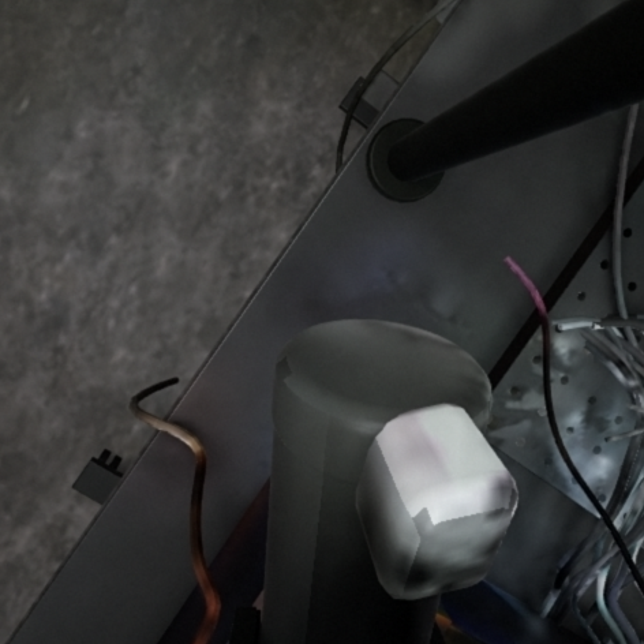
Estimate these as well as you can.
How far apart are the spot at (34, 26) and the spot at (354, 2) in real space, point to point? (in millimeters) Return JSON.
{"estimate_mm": 630}
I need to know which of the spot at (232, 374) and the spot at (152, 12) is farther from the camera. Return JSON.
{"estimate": "spot at (152, 12)"}
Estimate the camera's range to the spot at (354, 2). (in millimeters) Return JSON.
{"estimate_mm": 1055}
